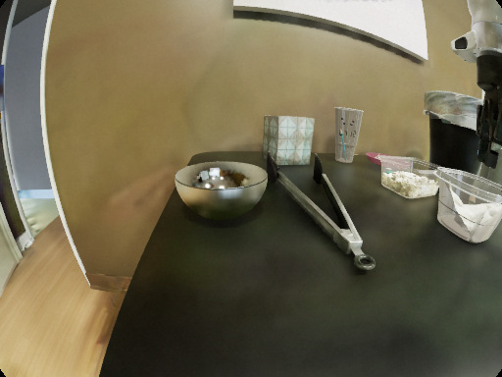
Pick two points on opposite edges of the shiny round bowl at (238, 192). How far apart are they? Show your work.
Actual size ≈ 10.4 cm
Edge pixels: (177, 190), (264, 190)
Size in the image = 264 - 177 = 87 px
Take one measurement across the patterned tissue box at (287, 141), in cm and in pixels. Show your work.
Actual size ≈ 13.2 cm
Edge pixels: (286, 164), (289, 115)
Size in the image = √((289 - 286)² + (164 - 115)²) = 49 px
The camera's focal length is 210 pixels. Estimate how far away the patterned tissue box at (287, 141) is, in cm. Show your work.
Distance from the camera = focal length × actual size / size in the image = 210 × 13.2 / 49 = 56.6 cm
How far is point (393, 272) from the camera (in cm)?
17.7
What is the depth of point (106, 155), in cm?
66.9
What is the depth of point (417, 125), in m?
0.801
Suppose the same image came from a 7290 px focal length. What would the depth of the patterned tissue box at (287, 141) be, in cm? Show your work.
Distance from the camera = focal length × actual size / size in the image = 7290 × 13.2 / 49 = 1963.8 cm
